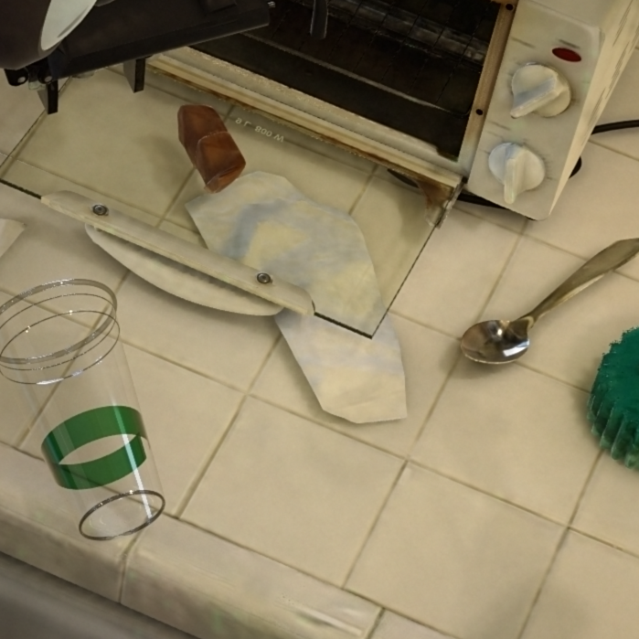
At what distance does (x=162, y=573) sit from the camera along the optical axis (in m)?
1.636

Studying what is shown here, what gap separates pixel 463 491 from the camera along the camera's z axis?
1.709m

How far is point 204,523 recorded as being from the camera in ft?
5.458

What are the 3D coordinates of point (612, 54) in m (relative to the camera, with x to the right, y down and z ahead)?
(0.197, -0.178, 1.806)

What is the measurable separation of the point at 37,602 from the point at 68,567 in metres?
0.050

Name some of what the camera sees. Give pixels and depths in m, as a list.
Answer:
- metal spoon (514, 344): 1.790 m
- clear container (75, 399): 1.626 m

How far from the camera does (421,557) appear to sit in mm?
1671

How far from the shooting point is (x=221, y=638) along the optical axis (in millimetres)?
1655

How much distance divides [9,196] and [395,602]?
1.312 ft

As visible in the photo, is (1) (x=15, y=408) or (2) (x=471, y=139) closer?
(1) (x=15, y=408)

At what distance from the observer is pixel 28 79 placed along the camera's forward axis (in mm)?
1719

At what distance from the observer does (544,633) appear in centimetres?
164.7

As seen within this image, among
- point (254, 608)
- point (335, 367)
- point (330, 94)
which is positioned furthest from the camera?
point (330, 94)

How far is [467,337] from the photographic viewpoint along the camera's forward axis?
177.1 centimetres

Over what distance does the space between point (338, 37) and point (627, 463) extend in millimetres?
388

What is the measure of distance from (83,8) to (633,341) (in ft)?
2.445

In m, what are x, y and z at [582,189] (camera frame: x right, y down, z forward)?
(0.186, -0.092, 1.897)

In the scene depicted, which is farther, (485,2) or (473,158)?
(485,2)
